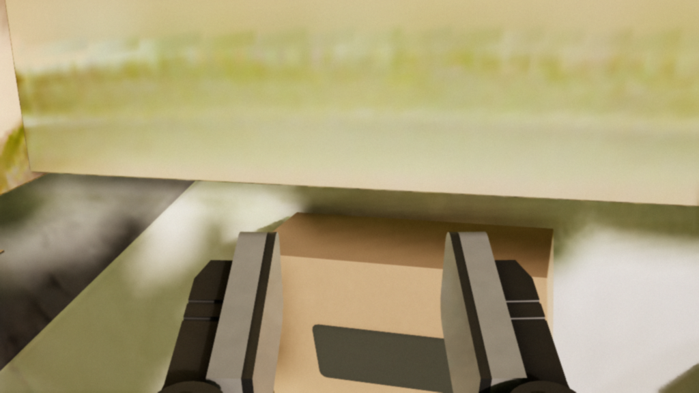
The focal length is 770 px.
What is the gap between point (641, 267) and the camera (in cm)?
39.0

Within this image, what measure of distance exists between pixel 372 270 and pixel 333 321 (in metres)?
0.037

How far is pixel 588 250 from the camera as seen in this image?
392 millimetres

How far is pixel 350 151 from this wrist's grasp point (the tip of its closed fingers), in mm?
26

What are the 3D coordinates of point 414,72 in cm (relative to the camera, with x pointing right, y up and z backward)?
(1.1, 2.1, -12.9)

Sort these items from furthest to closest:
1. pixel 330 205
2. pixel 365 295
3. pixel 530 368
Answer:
pixel 330 205
pixel 365 295
pixel 530 368

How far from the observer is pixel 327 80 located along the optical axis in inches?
5.17

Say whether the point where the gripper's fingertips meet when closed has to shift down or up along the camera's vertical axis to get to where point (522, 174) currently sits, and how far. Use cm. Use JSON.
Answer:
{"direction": "up", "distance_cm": 2.1}

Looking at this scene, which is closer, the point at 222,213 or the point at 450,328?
the point at 450,328

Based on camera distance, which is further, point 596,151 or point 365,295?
point 365,295

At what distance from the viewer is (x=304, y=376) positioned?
14.89 inches

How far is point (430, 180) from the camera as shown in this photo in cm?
13.4

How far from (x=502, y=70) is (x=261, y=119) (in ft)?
0.139

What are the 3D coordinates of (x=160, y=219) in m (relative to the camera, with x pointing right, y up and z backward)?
(-0.105, -0.013, -0.427)

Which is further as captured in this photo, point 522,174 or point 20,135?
point 20,135

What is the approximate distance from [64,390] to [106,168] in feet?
1.247

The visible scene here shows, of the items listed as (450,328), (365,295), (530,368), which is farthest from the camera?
(365,295)

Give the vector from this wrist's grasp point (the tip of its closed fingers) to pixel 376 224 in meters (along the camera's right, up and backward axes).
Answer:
(0.011, 0.003, -0.244)

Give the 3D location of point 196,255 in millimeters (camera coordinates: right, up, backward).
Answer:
(-86, -33, -431)

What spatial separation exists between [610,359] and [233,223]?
21.6cm

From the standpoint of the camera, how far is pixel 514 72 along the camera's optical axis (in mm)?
126

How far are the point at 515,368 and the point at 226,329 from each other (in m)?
0.043

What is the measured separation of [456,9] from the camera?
0.125 m

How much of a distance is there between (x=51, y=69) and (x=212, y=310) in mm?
54

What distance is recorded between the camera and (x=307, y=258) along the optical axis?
34.7 centimetres

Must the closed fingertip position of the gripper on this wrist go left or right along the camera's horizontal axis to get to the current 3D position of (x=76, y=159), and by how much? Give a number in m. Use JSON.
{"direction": "left", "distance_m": 0.054}

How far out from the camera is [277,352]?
140mm
